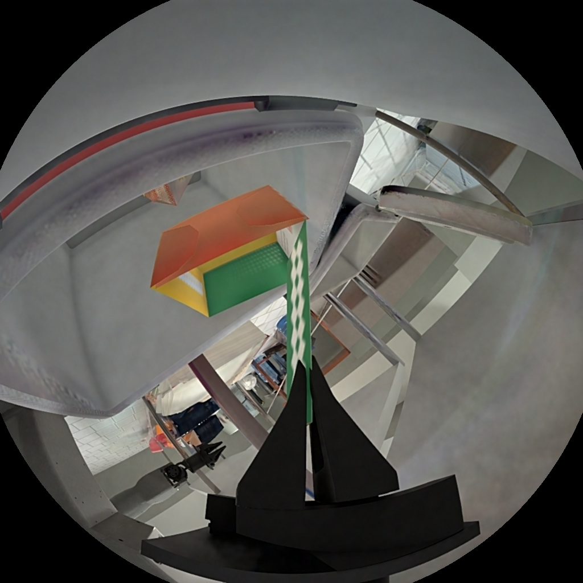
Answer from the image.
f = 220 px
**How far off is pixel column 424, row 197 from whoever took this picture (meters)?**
0.229 m

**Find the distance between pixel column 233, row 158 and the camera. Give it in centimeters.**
9.2 cm

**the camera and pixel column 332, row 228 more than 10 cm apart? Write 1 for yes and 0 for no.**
1

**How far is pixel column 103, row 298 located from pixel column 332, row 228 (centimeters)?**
35.5 cm

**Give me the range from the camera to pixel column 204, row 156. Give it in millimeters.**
80 mm

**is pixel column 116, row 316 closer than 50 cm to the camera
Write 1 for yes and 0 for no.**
1

